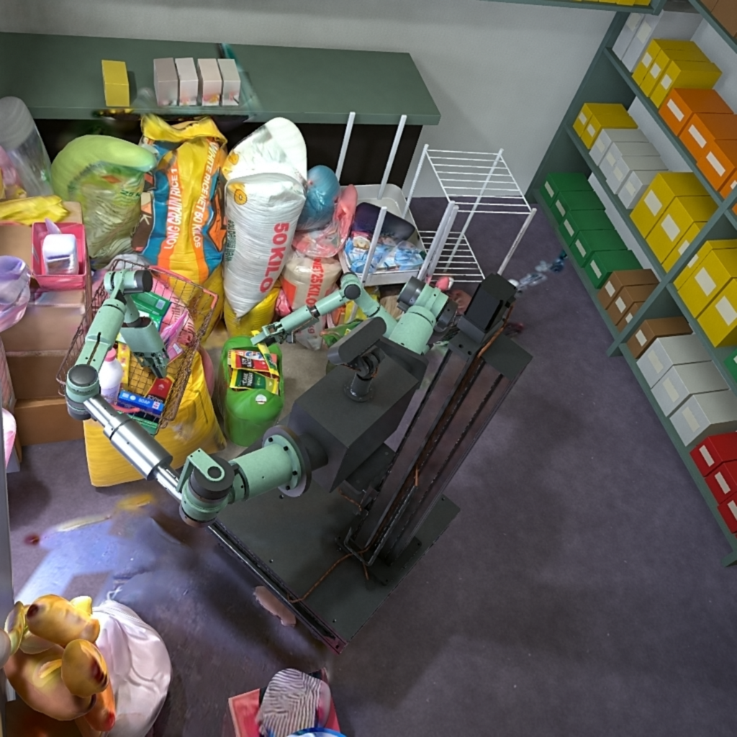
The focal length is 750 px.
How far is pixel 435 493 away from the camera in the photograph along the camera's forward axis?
5.571ft

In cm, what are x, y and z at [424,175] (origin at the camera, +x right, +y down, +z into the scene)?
(26.1, -90.1, 350.1)

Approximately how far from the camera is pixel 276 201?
2307mm

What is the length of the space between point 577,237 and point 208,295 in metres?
1.748

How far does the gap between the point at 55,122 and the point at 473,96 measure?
66.93 inches

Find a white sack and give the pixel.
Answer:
(253, 205)

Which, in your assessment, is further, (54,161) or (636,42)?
(636,42)

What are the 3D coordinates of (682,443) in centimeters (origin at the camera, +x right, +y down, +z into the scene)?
(122.8, 29.4, 292.1)

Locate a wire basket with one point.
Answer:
(215, 302)

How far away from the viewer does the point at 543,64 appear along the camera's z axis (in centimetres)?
315.9

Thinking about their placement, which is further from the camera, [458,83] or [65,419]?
[458,83]

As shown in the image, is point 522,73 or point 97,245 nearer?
point 97,245

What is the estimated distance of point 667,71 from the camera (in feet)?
9.248

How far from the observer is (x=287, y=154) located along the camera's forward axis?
2397 mm

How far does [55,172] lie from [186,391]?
78.2cm

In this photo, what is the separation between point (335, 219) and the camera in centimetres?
260.8

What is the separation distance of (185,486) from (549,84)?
2.543 meters

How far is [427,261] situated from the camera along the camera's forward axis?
2.570 m

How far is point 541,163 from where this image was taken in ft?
11.765
